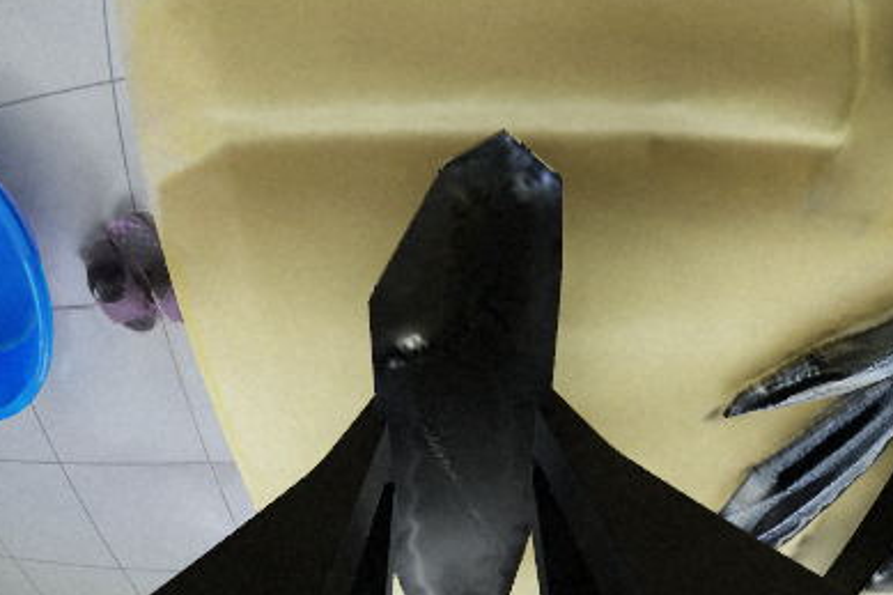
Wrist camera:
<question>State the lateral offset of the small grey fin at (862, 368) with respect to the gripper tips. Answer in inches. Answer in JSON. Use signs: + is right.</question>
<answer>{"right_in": 4.0}</answer>
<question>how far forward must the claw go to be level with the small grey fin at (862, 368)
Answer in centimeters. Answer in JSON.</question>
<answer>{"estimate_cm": 0.5}</answer>
